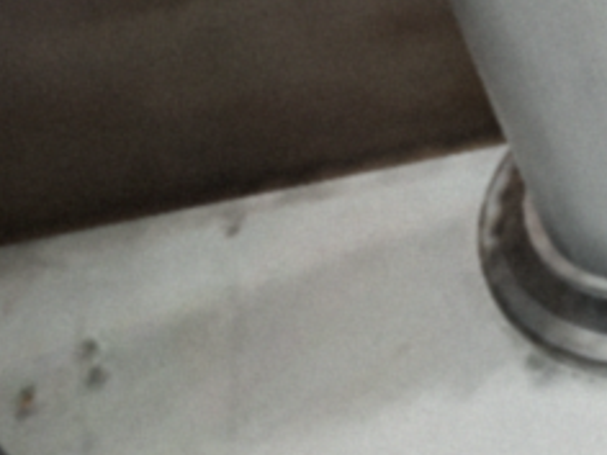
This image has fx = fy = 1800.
pixel (91, 343) depth (metres): 0.262
pixel (271, 194) depth (from camera) (metres): 0.267
dist pixel (600, 415) to pixel (173, 253) (metres): 0.069
range to pixel (600, 415) (metres): 0.231
point-to-point distance pixel (207, 325)–pixel (160, 420) (metres): 0.016
pixel (91, 343) ↔ pixel (369, 294) distance (metres): 0.042
pixel (207, 325) depth from viewpoint (metres): 0.258
sensor-to-pixel (369, 294) distance (metres): 0.252
